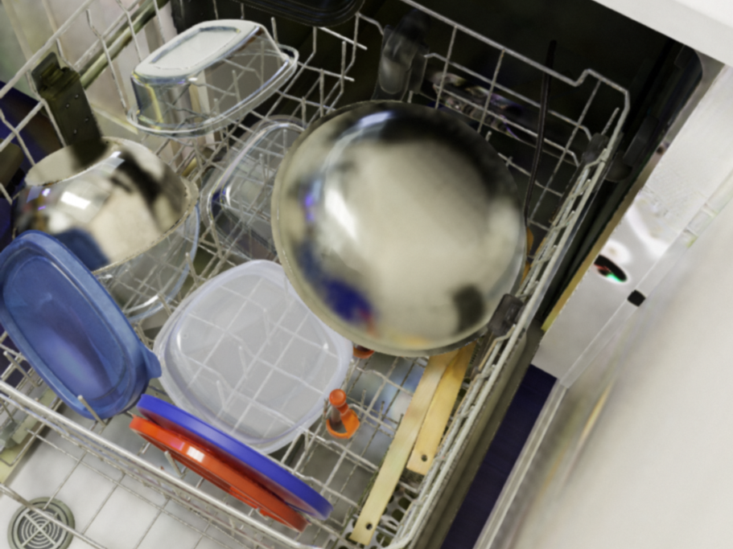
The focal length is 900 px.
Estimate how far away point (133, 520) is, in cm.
116.9
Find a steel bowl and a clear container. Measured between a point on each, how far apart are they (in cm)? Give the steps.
Steel bowl: at (105, 200), depth ≈ 82.1 cm
Clear container: at (199, 86), depth ≈ 90.2 cm
Gap across the image ≈ 13.7 cm
Depth gap = 90.2 - 82.1 = 8.1 cm
Distance = sqrt(gap across the image^2 + depth gap^2) = sqrt(13.7^2 + 8.1^2) = 15.9 cm
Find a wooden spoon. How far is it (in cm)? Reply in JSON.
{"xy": [407, 441], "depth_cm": 88.6}
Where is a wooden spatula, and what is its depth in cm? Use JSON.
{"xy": [440, 403], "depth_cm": 91.0}
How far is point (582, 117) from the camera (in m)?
0.96
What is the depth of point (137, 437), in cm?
121.4
